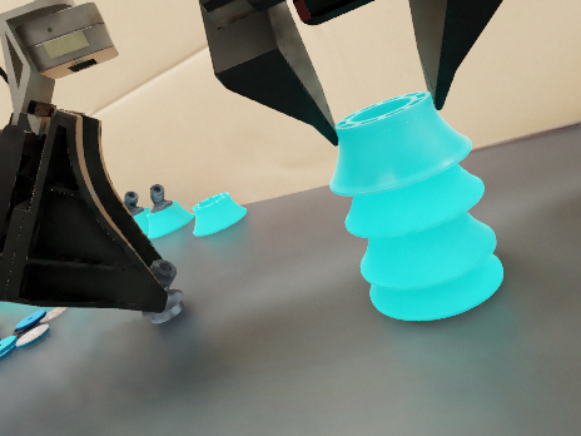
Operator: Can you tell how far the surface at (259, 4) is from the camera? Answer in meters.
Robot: About 0.105 m
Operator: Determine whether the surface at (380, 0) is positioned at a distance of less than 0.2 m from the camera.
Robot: Nope
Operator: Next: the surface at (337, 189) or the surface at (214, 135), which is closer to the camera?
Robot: The surface at (337, 189)
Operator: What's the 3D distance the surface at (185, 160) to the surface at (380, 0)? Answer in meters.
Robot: About 0.297 m
